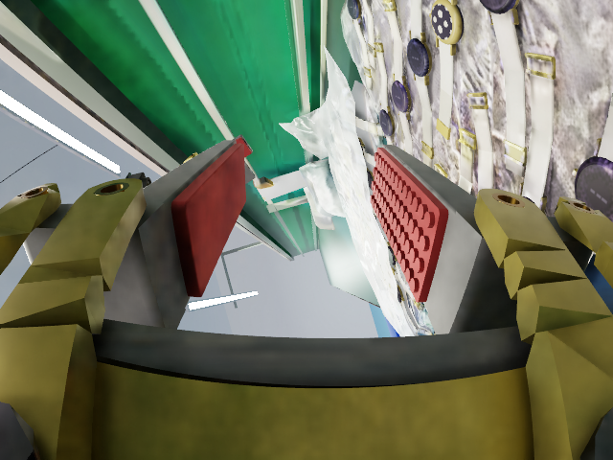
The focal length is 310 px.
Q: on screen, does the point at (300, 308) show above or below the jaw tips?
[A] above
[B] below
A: B
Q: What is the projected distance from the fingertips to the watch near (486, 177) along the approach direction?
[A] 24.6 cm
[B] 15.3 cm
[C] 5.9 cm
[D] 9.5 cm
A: D
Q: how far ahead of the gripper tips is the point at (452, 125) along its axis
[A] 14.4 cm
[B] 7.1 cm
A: A
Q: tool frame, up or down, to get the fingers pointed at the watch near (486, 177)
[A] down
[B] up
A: A
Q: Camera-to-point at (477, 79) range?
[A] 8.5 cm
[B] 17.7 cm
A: B
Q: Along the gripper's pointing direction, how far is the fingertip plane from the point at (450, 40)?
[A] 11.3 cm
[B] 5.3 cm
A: A
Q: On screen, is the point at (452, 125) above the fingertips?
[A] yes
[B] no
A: A
